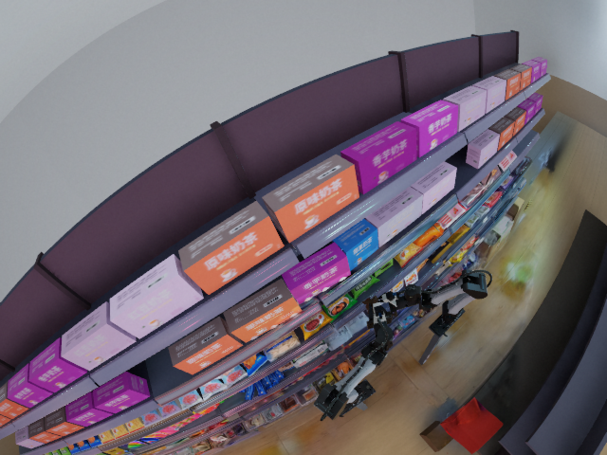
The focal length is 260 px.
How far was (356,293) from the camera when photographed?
1282mm

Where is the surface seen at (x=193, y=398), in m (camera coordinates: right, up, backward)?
(-0.575, -0.892, -1.088)

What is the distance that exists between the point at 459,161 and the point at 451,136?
51.5cm

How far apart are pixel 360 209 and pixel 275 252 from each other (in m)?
0.307

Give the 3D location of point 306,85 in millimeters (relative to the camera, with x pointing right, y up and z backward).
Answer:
(12, 530, -889)

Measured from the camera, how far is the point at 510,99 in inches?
43.40

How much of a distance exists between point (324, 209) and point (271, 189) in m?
0.303

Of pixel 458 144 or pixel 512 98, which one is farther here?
pixel 512 98

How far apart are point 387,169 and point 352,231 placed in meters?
0.317

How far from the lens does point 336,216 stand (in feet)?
2.731

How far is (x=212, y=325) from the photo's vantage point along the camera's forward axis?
3.072 feet

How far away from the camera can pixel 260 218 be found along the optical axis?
713 mm

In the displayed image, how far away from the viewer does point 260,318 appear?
92.6 centimetres

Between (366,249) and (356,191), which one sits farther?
(366,249)

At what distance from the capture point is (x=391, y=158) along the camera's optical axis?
0.842 metres

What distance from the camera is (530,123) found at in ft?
4.825

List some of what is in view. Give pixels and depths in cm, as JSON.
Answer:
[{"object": "orange box", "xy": [277, 296], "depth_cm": 95.8}, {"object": "purple box", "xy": [327, 263], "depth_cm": 100.1}]

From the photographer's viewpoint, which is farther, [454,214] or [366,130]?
[454,214]
